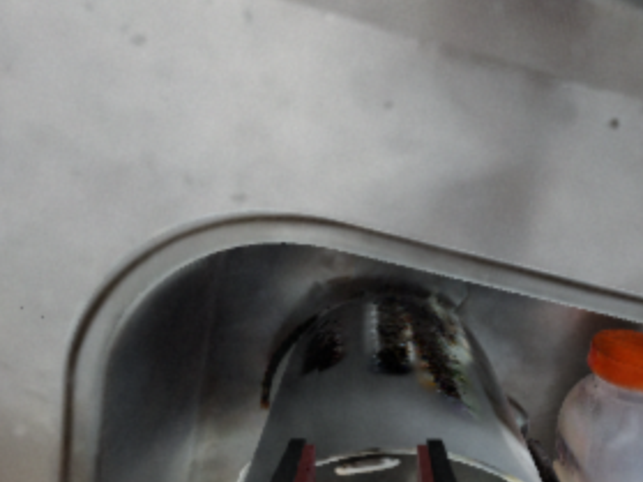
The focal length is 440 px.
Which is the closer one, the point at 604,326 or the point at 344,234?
the point at 344,234

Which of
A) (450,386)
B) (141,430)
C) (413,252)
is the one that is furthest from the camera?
(141,430)

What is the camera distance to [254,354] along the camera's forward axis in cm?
30.0

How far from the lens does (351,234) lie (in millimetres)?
138

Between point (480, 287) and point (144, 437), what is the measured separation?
0.648 feet

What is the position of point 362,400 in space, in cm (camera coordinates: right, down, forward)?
(1.8, 6.6, 17.9)

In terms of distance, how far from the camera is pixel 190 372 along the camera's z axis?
10.23 inches

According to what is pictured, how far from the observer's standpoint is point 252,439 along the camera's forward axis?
0.325m

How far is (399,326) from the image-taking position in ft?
0.759

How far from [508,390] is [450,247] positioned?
0.204 m

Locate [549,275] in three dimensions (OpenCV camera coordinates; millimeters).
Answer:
(74, 12, 133)

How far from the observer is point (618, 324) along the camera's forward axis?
0.856 feet

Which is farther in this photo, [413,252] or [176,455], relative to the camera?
[176,455]

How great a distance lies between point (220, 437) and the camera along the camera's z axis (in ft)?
1.051

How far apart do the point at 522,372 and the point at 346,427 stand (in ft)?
0.560

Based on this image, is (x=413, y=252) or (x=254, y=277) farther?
(x=254, y=277)

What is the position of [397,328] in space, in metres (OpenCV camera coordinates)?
(0.042, 0.047, 0.229)

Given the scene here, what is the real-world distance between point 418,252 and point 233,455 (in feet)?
0.855

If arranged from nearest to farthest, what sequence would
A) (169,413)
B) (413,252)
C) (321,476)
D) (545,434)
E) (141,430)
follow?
(413,252) → (321,476) → (141,430) → (169,413) → (545,434)

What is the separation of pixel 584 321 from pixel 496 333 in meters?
0.056

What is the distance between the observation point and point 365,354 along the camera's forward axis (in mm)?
211

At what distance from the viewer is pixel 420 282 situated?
27.0cm

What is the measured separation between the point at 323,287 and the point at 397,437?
13.2 cm
